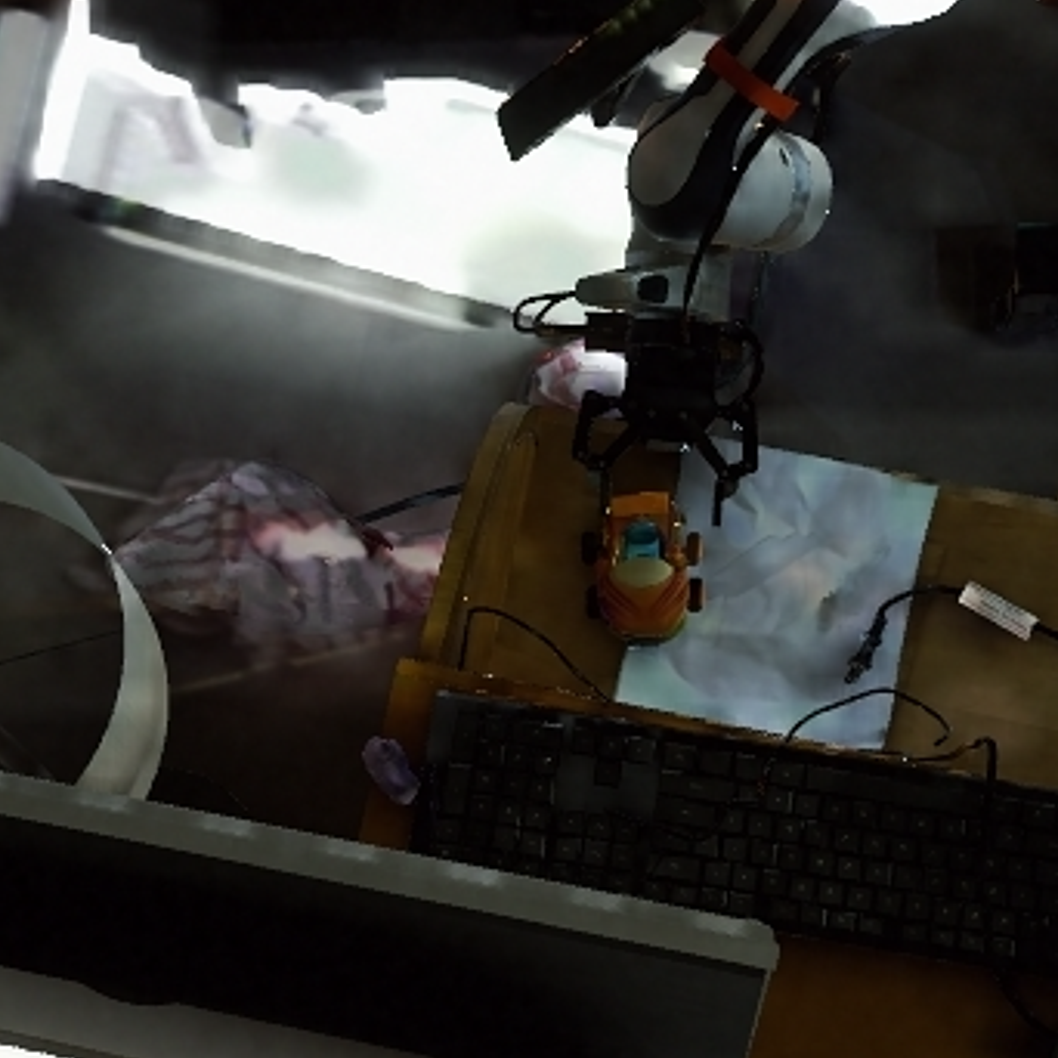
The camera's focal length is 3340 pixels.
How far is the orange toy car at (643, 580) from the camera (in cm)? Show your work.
True size ≈ 12.4 cm
Opposite edges: (635, 495), (650, 646)
Apparent size = √((650 - 635)² + (646 - 495)²) = 152 px
Distance = focal length × true size / apparent size = 3340 × 12.4 / 152 = 272.5 cm
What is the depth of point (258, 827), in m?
1.491
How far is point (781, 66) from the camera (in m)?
2.515
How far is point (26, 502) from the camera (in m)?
2.475
